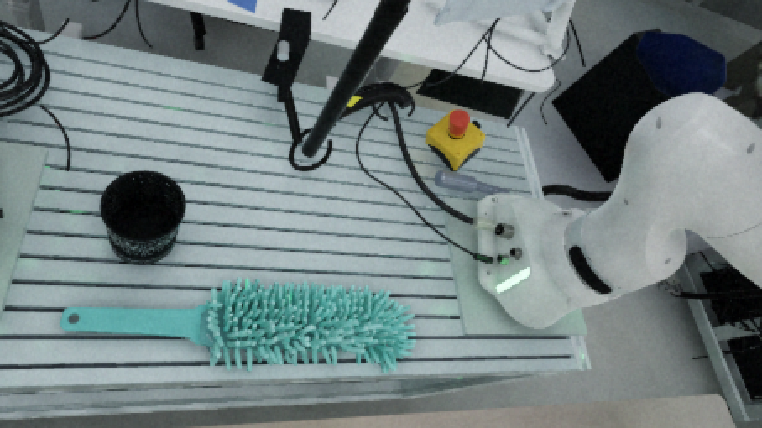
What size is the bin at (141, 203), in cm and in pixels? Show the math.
Physical span ≈ 8.6 cm
Edge pixels: (106, 227), (186, 204)
Apparent span = √((186 - 106)² + (227 - 204)²) = 83 px
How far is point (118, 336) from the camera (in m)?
0.541
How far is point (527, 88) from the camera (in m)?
0.899
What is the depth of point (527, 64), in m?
0.912
